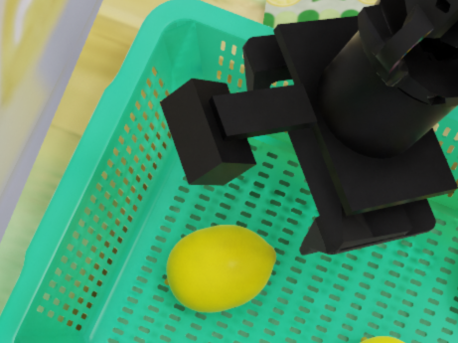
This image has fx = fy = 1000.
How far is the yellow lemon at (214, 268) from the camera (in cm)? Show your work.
Physical size ≈ 7.1 cm
Opposite edges: (165, 268), (272, 268)
Apparent size = 272 − 165 = 107 px
Distance from the camera = focal length × physical size / apparent size = 1000 × 7.1 / 107 = 66.4 cm
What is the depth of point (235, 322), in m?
0.69
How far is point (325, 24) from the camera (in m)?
0.51
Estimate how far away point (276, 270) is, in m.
0.70
